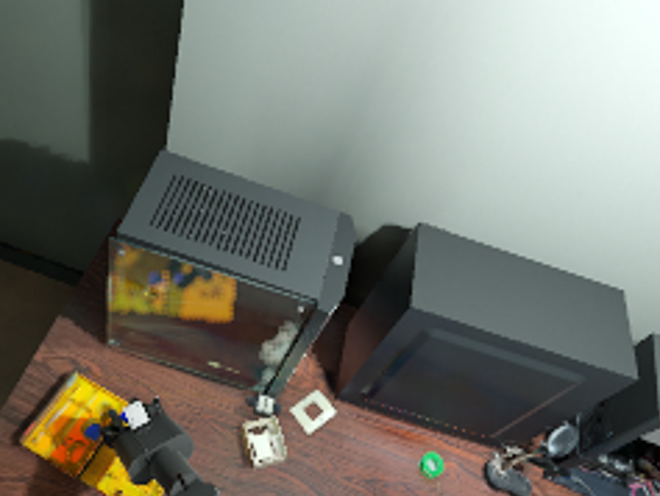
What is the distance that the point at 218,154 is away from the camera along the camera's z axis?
3.764ft

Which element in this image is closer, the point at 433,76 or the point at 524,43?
the point at 524,43

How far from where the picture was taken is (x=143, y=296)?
1009 millimetres

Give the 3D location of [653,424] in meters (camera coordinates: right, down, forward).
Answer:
(0.542, 0.297, 1.056)

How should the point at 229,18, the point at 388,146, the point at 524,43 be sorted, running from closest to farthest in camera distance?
the point at 524,43 → the point at 229,18 → the point at 388,146

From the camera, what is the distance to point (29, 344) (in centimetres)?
187.7

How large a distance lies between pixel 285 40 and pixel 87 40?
1.785 feet

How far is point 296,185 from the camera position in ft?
3.821

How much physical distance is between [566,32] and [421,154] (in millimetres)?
301

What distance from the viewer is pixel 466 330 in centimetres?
98.4

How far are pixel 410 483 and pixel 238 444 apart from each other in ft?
1.160

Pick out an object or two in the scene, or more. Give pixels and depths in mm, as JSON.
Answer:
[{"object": "computer case", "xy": [196, 266], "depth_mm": 911}, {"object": "cream switch box", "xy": [263, 438], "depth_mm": 1180}, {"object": "dark panel", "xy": [483, 352], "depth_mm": 1016}, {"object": "black magnifier stand", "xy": [566, 436], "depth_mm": 1106}]

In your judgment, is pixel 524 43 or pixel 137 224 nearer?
pixel 524 43

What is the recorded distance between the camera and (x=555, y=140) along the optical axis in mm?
958

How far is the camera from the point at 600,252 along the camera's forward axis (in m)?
1.123

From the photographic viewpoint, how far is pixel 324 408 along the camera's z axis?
1248mm

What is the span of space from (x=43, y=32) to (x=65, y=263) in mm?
909

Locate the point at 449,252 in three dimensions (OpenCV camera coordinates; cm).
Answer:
(20.2, 0.5, 104.7)
